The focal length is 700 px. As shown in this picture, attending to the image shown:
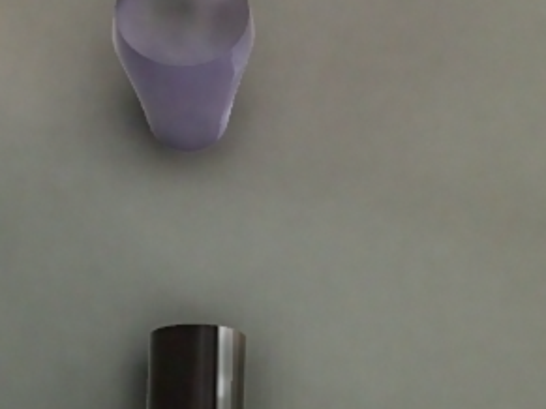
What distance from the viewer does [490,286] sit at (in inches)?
5.66

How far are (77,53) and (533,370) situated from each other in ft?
0.39

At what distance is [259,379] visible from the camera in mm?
131

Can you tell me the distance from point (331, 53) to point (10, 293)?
3.48 inches

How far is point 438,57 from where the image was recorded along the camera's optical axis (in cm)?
16.8

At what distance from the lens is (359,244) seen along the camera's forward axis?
14.5 cm

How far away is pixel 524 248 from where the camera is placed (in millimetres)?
148

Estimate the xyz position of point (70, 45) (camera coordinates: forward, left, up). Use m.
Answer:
(0.161, 0.046, 0.035)

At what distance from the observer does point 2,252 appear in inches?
5.44

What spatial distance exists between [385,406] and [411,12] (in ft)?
0.31

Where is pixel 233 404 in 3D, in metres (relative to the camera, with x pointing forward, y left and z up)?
(0.115, 0.007, -0.034)

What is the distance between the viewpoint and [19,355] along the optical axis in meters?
0.13

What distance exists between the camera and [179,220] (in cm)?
14.5

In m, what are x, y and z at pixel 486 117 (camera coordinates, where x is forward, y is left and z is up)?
(0.162, -0.047, 0.019)

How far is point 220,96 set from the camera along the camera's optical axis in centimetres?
13.3
